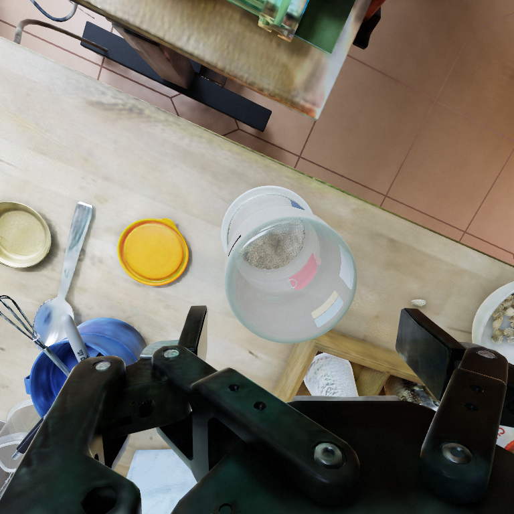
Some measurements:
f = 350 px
gripper nearer the tall clear plastic jar at 280,268 vs the orange lid at 159,258: tall clear plastic jar
tool tip to the blue container at 133,338 (cm): 29.8
fingertips → the surface at 130,225 (cm): 27.9
the grey marker forward distance from tips along the approach axis (cm): 16.4
